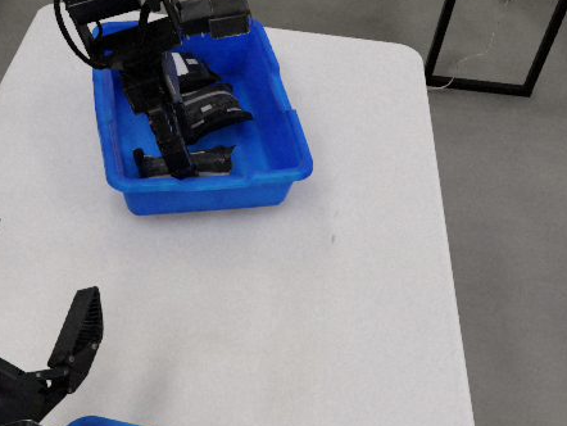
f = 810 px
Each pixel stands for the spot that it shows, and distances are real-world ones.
Prompt: Any idea how far point x=406, y=173 is from point x=314, y=222?
Response: 159 mm

Prompt: What distance is point x=449, y=385 from the camera at?
Response: 847 mm

Prompt: From the camera's viewpoint, is point x=107, y=232 closer in than point x=227, y=417?
Response: nope

